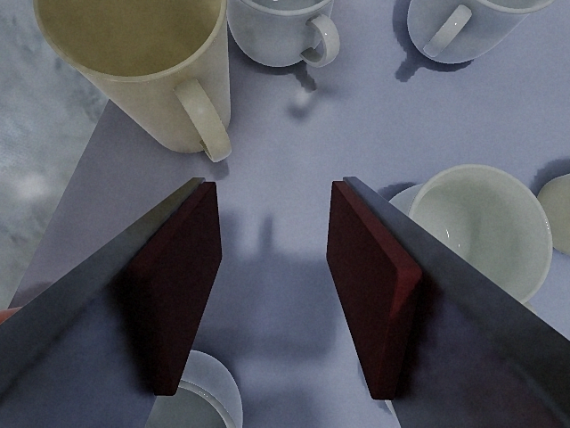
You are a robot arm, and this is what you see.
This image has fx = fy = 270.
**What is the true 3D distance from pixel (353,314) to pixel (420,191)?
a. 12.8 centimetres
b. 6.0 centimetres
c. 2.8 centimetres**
a

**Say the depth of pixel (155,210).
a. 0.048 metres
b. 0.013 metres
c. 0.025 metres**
a

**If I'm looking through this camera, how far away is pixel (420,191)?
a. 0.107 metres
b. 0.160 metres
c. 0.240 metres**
b

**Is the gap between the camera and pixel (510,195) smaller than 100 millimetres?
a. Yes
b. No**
b

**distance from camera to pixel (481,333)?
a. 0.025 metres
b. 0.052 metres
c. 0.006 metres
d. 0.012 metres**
a

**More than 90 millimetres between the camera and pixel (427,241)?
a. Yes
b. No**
b

